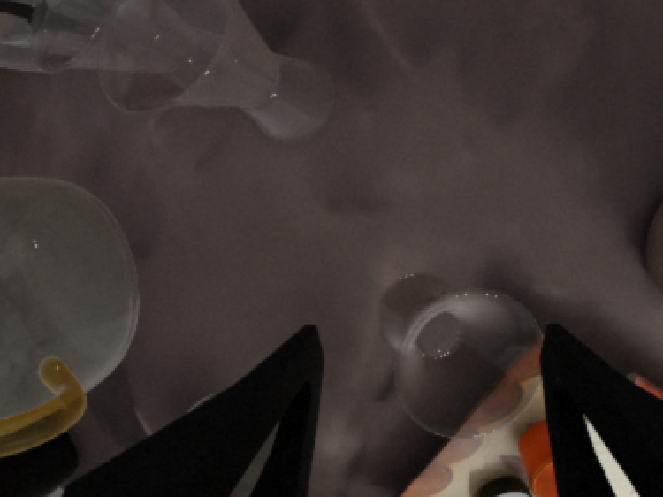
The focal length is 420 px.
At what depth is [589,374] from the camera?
67 millimetres

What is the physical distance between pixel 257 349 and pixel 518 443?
0.14 m

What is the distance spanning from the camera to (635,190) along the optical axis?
157 millimetres

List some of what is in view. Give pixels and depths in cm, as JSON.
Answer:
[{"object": "clear jigger", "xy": [467, 354], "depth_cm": 13.8}, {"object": "glass jug", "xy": [39, 321], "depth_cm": 15.3}]

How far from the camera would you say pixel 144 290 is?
235 millimetres

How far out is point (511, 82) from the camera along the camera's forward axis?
16.6cm

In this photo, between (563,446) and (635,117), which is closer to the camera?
(563,446)

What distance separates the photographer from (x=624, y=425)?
0.05 m

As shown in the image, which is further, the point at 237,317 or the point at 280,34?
the point at 237,317

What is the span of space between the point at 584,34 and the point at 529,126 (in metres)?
0.06

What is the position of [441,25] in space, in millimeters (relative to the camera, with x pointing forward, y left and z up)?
(171, -47, 105)

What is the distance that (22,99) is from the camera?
0.25 m

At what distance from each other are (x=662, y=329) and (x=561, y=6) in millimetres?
173

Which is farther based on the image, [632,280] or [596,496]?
[632,280]

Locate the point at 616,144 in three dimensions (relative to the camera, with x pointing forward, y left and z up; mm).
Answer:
(156, -130, 49)

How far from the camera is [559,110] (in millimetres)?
162

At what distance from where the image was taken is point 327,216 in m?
0.20

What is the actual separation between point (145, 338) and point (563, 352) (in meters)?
0.23
